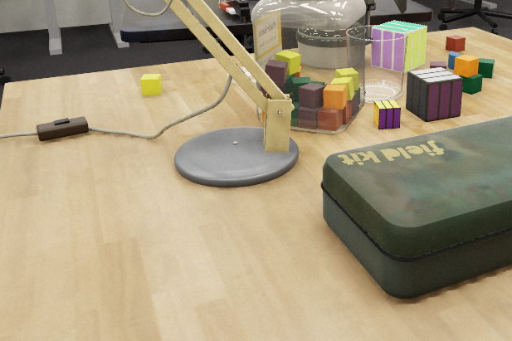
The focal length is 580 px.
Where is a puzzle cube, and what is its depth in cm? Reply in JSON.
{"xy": [430, 94], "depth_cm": 75.3}
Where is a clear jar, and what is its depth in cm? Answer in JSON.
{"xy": [328, 61], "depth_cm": 69.1}
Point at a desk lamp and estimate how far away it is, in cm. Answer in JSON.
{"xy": [257, 163], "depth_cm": 62.4}
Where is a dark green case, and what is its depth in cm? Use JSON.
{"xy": [438, 236], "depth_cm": 42.5}
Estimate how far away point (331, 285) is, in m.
0.456
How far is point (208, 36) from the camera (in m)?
0.590
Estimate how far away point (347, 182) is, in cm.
47.7
